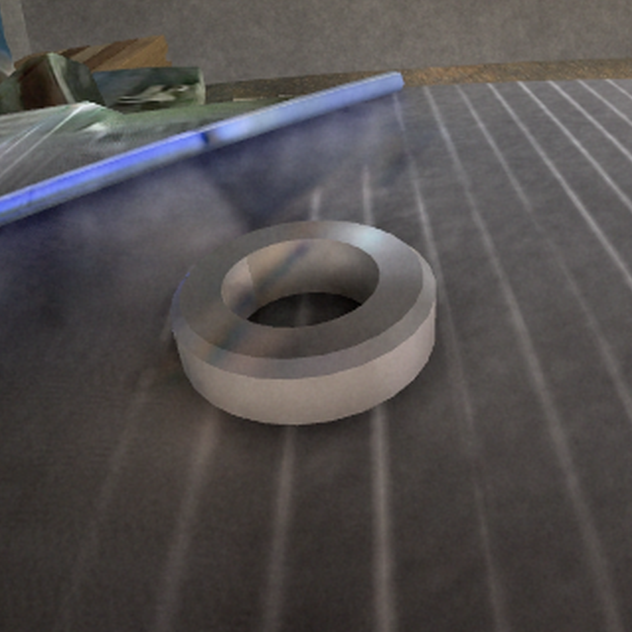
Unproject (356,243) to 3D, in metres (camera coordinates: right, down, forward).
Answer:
(0.007, -0.013, 0.107)

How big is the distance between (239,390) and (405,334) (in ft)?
0.08

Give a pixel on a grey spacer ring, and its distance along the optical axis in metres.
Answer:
(301, 364), 0.084 metres

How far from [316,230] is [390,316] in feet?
0.10

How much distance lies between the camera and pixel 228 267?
0.10 m

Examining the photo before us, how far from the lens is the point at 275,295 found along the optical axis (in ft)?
0.38

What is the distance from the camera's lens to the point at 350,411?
8.9 centimetres

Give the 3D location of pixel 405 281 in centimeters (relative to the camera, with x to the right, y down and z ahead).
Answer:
(1.4, -0.5, 9.6)

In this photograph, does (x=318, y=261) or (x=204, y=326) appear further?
(x=318, y=261)

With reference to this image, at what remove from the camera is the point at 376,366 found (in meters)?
0.09

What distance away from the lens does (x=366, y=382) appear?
8.7cm

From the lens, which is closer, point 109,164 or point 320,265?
point 320,265

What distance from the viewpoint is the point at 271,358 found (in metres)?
0.09

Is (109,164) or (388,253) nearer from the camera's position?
(388,253)

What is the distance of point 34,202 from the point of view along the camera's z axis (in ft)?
0.52

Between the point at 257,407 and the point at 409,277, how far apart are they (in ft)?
0.10

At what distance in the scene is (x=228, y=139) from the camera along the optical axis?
183 mm
